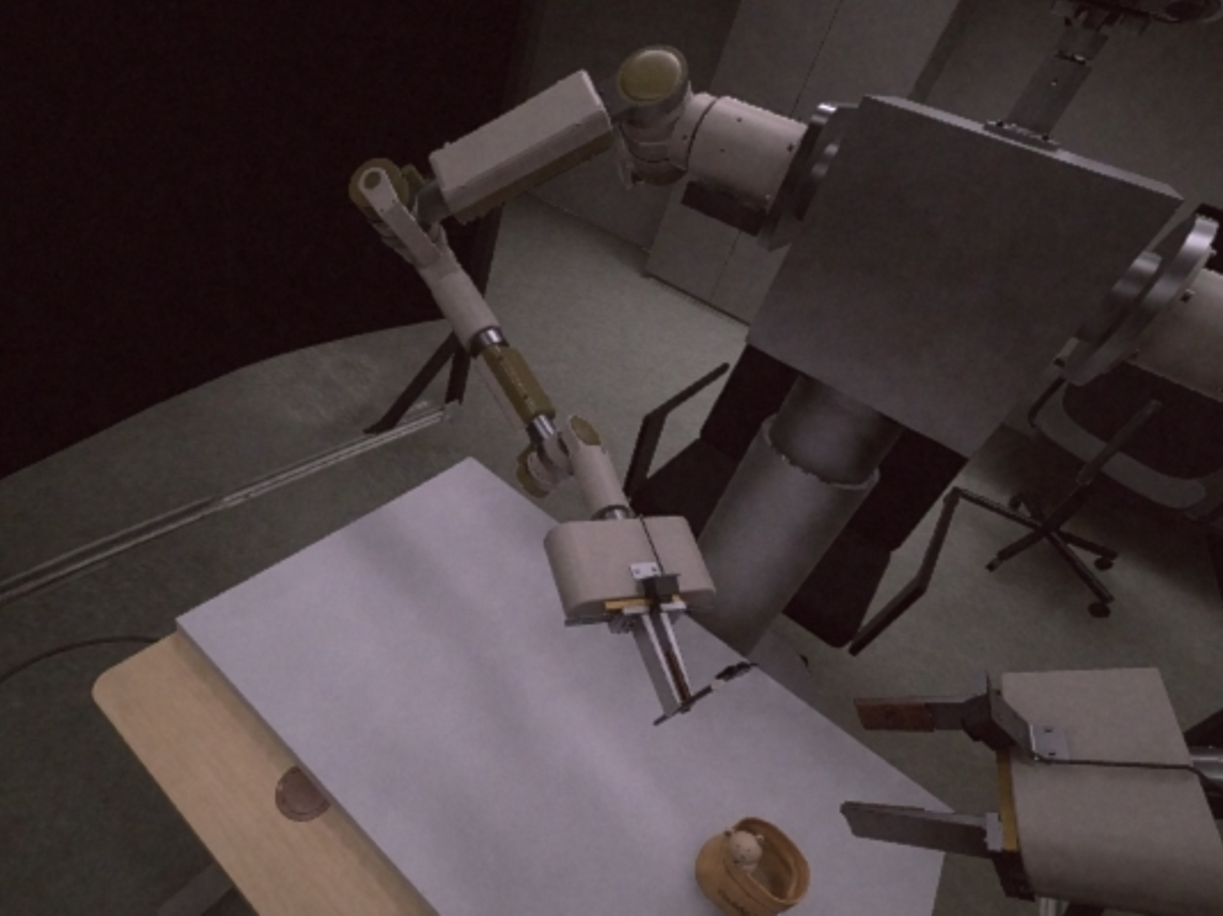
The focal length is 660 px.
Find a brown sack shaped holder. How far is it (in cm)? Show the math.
Position in the image: (751, 857)
Endpoints: (718, 906), (789, 835)
Span in the image = √((789 − 718)² + (906 − 835)²) = 100 px
True span ≈ 9.5 cm
Distance from the camera = focal length × true span ÷ span in the image = 660 × 9.5 ÷ 100 = 62.7 cm
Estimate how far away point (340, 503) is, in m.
1.906
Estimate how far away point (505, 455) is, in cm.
226.8
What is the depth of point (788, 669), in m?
1.314
